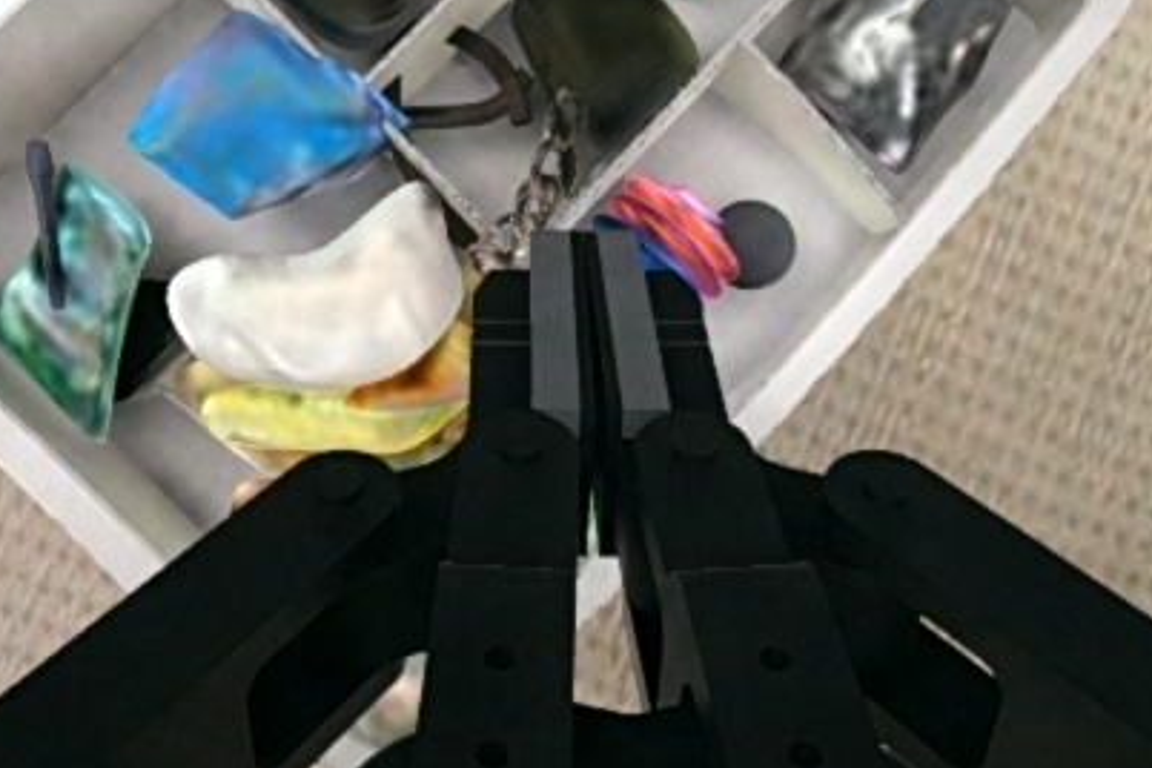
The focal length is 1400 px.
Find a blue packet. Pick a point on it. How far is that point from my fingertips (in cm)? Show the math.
Where the fingertips would meet: at (581, 319), depth ≈ 17.9 cm
Blue packet: at (285, 107), depth ≈ 24.8 cm
Forward = object depth − fingertip depth = 24.8 − 17.9 = 6.9 cm
Right of the fingertips ≈ -4.8 cm
Down from the fingertips ≈ -3.2 cm
Straight-line distance = √(forward² + right² + down²) = √(6.9² + (-4.8)² + (-3.2)²) = 9.0 cm
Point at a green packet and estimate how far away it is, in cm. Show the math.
Location: (35, 328)
Opposite edges: (8, 356), (144, 220)
Span in pixels = √((144 − 8)² + (356 − 220)²) = 192 px
Physical span ≈ 3.5 cm
Depth = focal length × physical span ÷ span in pixels = 1400 × 3.5 ÷ 192 = 25.5 cm
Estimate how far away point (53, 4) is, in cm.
24.9
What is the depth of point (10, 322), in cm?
25.2
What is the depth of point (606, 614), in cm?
46.2
